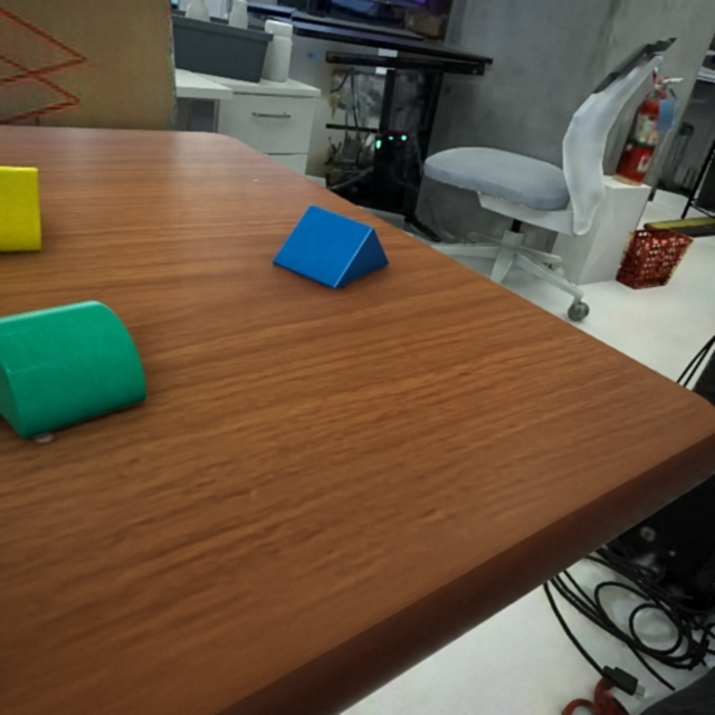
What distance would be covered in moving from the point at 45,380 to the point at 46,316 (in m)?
0.018

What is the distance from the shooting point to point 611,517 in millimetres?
163

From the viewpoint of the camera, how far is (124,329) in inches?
6.17

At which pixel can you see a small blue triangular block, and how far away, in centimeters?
(358, 245), 24.3 centimeters

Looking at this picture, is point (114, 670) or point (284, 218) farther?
point (284, 218)

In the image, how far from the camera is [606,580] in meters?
1.219

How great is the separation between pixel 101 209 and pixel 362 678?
21.7 cm

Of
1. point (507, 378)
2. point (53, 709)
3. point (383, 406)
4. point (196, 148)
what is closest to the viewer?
point (53, 709)

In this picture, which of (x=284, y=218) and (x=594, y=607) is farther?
(x=594, y=607)

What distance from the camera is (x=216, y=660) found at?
0.344ft

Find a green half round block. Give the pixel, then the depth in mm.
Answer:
[59,373], 143 mm

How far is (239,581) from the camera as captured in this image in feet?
0.390

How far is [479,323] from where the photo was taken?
0.781ft

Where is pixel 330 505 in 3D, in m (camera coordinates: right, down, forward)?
(-0.006, 0.031, 0.141)

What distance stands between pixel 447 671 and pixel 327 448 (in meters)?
0.954

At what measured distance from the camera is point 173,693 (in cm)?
9.9

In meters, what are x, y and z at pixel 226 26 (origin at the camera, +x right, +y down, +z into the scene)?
(-0.343, -0.866, 1.738)

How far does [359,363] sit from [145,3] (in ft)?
1.016

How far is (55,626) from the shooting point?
105 mm
